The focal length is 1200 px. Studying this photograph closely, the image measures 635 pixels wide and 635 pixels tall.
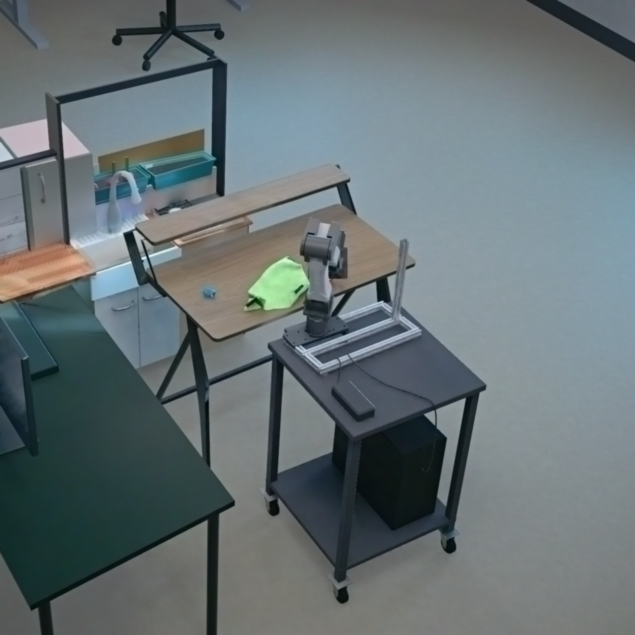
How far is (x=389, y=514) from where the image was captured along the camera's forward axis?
12.380 ft

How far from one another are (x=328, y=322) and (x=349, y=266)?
1.144 feet

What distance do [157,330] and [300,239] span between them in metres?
0.74

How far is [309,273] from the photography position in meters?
3.43

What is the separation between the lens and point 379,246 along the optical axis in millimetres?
4046

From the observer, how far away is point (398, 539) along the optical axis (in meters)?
3.77

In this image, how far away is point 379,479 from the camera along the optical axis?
376.1 cm

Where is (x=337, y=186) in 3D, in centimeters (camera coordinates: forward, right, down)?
(423.7, 7.1, -46.3)

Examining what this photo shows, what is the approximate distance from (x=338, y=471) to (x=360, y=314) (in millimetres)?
586

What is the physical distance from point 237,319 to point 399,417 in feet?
2.06

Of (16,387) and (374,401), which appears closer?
(16,387)

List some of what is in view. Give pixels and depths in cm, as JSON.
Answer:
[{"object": "green cloth", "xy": [277, 277], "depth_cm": 386.6}]

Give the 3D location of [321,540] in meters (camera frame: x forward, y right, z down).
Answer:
(3.743, 0.012, 0.697)

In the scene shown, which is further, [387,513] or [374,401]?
[387,513]

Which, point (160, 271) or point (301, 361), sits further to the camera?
point (160, 271)

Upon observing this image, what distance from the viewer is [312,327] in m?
3.58

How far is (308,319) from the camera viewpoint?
3.58 metres

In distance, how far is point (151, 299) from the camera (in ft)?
14.17
